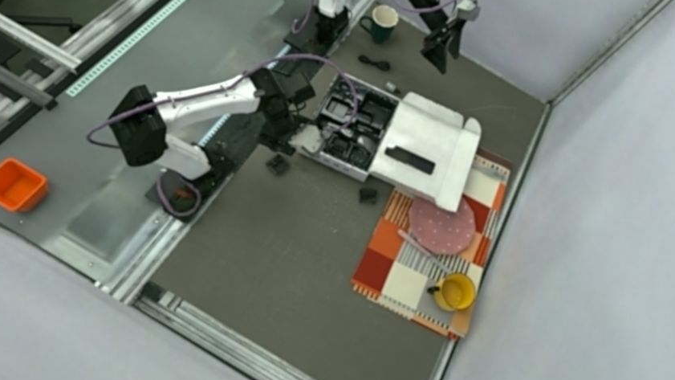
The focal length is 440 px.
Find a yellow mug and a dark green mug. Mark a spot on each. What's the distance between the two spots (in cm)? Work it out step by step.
Yellow mug: at (457, 289), depth ≈ 120.0 cm
Dark green mug: at (381, 31), depth ≈ 141.7 cm
Gap across the image ≈ 78.8 cm
Depth gap = 141.7 − 120.0 = 21.7 cm
Straight-line distance = √(gap across the image² + depth gap²) = √(78.8² + 21.7²) = 81.7 cm
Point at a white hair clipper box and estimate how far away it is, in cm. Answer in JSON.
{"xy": [408, 150], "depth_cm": 128.1}
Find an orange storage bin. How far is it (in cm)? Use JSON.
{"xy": [10, 185], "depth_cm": 104.3}
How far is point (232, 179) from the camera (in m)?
1.19
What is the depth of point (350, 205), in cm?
123.6
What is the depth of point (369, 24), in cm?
152.2
